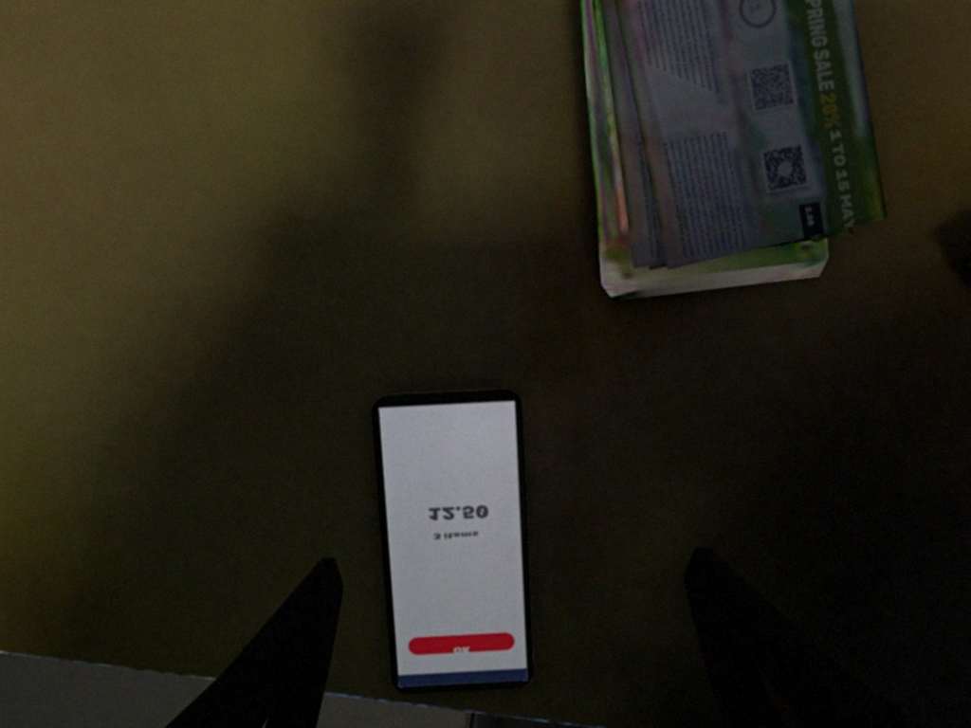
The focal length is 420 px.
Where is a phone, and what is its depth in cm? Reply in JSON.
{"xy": [436, 630], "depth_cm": 22.0}
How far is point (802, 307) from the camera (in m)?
0.216
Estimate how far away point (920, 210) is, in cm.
21.3
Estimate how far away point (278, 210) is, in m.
0.210
